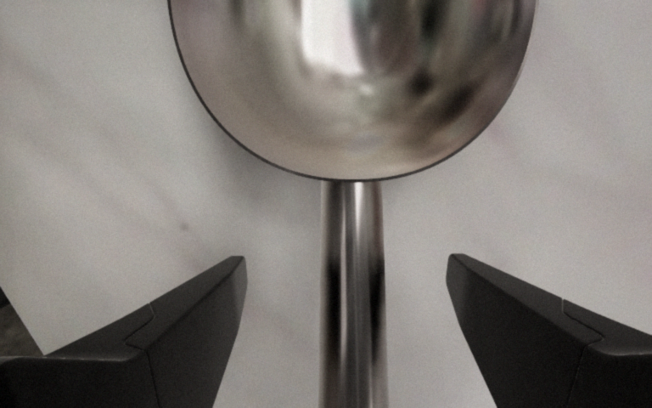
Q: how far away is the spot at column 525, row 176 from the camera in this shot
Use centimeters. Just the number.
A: 16.3
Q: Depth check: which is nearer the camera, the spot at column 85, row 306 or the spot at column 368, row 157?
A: spot at column 368, row 157
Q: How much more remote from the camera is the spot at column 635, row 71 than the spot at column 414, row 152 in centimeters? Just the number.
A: 4.6
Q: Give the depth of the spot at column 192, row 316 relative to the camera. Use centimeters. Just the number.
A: 7.3
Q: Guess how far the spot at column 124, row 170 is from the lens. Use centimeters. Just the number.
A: 14.3
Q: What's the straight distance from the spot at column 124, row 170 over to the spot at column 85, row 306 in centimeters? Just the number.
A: 6.2
